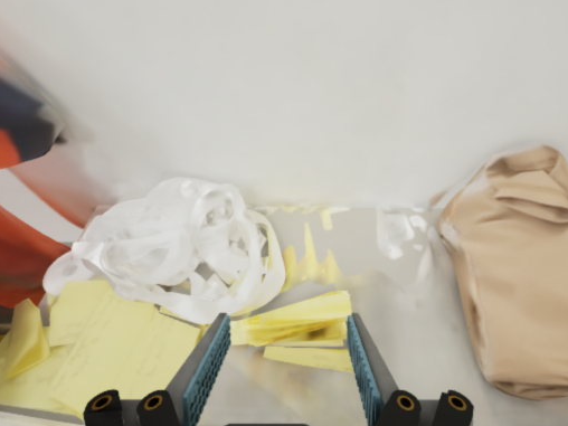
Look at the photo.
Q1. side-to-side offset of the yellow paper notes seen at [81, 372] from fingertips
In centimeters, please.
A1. About 21.6 centimeters to the left.

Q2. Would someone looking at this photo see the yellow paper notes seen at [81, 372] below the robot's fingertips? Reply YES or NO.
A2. YES.

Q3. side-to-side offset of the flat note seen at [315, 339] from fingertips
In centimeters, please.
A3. About 2.4 centimeters to the right.

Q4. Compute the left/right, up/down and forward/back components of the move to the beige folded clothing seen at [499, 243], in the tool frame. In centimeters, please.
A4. You'd move 23.0 centimeters to the right, 2.8 centimeters up and 9.6 centimeters forward.

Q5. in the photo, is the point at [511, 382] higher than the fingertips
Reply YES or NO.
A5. NO.

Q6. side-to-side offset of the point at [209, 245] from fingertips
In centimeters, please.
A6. About 10.6 centimeters to the left.

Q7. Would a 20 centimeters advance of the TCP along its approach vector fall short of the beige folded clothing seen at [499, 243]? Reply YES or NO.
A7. NO

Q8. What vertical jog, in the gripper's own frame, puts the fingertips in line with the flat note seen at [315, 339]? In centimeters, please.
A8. The up/down offset of the flat note seen at [315, 339] from the tool axis, in the gripper's frame, is 7.8 centimeters down.

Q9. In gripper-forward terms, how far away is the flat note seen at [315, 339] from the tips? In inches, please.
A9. Roughly 3.2 inches ahead of the tips.

